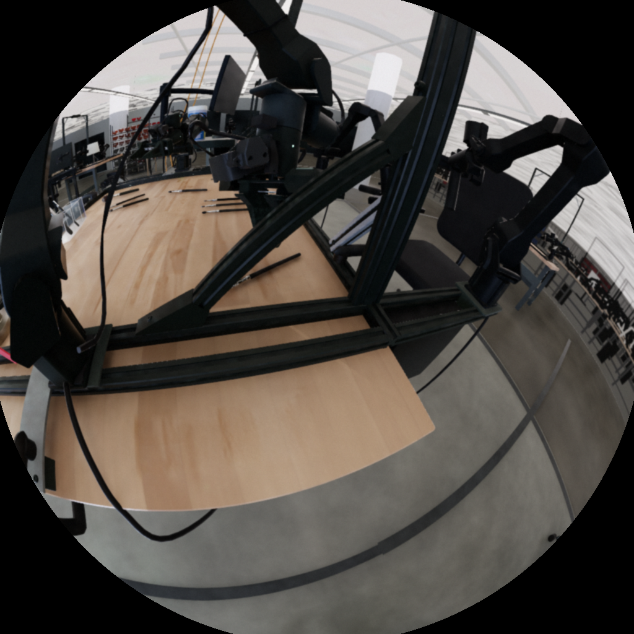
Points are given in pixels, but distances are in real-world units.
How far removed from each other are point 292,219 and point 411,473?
1077 millimetres

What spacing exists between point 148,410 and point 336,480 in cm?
83.8

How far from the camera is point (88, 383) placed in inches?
5.11

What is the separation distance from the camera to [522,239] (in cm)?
25.2

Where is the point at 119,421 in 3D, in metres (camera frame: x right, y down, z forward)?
(-0.186, 0.098, 0.138)

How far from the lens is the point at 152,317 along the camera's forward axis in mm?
188

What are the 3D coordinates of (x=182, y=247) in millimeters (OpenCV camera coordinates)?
(-237, -123, 337)

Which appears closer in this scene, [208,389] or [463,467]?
[208,389]

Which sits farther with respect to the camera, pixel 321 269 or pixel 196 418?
pixel 321 269

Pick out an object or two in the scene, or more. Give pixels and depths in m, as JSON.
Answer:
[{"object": "black rectangular panel", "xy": [225, 98], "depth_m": 0.820}]

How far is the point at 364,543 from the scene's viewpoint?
545mm

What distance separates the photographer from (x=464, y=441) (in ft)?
2.950

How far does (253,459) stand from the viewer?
0.154m

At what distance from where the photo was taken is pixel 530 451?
0.833 metres

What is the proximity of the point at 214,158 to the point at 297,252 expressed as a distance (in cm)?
21.9

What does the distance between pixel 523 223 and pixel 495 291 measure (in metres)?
0.138

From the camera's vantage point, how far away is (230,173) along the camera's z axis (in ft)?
0.597

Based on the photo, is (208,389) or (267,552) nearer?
(208,389)
